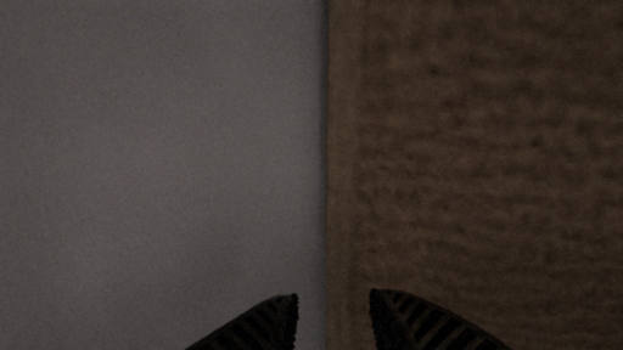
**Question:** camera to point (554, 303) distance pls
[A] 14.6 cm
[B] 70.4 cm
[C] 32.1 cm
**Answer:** A

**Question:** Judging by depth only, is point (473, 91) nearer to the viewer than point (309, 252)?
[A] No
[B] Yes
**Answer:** B

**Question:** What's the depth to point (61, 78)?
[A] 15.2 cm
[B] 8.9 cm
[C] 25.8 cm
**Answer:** A

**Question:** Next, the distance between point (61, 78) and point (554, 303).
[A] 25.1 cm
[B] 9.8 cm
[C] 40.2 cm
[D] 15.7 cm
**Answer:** D

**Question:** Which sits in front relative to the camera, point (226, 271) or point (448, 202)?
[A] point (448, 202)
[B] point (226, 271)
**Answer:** A

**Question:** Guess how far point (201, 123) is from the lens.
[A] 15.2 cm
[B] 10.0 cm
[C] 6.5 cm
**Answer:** A

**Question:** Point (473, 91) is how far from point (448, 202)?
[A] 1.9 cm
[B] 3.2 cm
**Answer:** B

